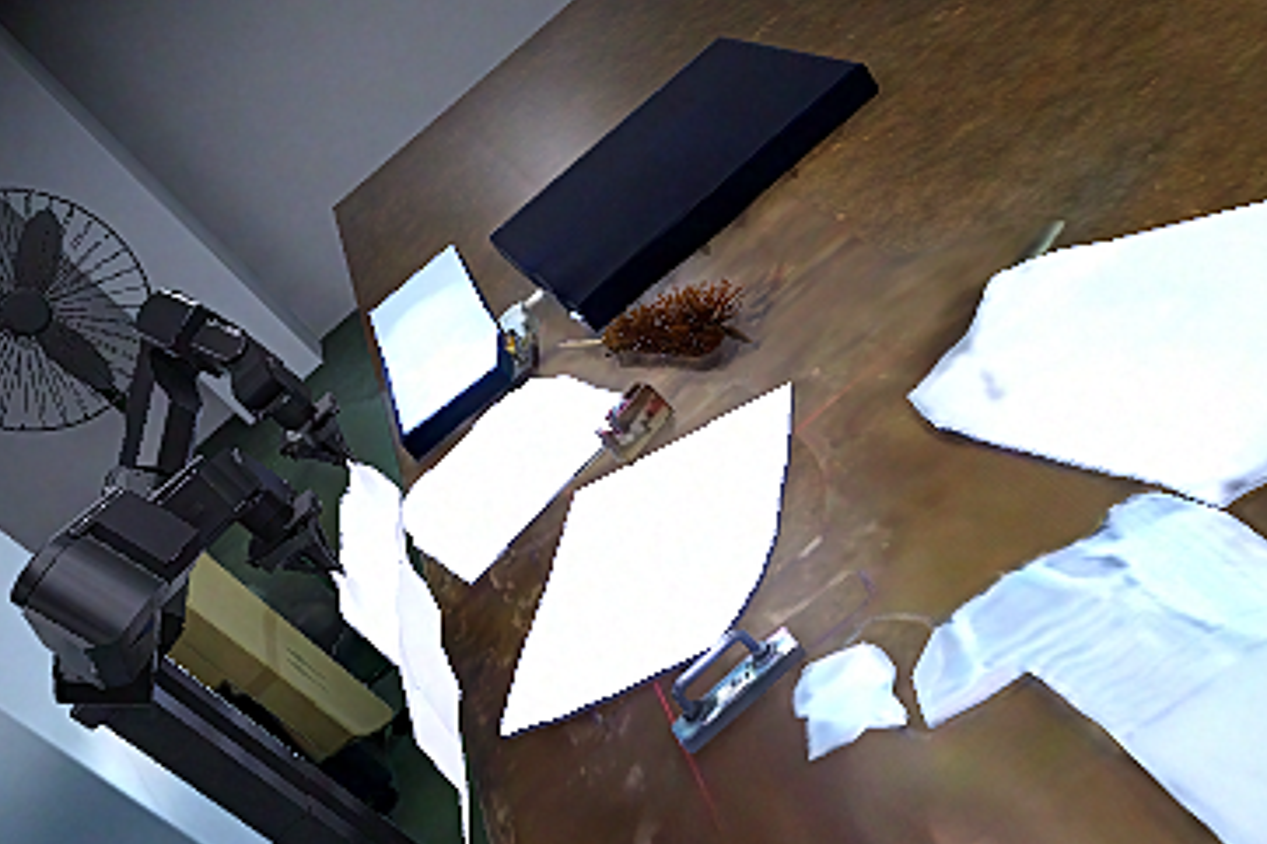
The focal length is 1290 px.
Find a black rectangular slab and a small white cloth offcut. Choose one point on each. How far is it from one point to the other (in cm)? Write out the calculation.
Black rectangular slab: pixel (642, 215), depth ≈ 289.6 cm
Small white cloth offcut: pixel (855, 691), depth ≈ 149.5 cm
Offset across the image ≈ 100.2 cm
Depth offset = 289.6 - 149.5 = 140.1 cm
Distance = √(offset across the image² + depth offset²) = √(100.2² + 140.1²) = 172.2 cm
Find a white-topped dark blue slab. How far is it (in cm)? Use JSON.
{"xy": [432, 358], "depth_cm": 315.8}
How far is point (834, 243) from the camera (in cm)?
238.7
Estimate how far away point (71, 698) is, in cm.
152.0
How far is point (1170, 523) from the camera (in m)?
1.38
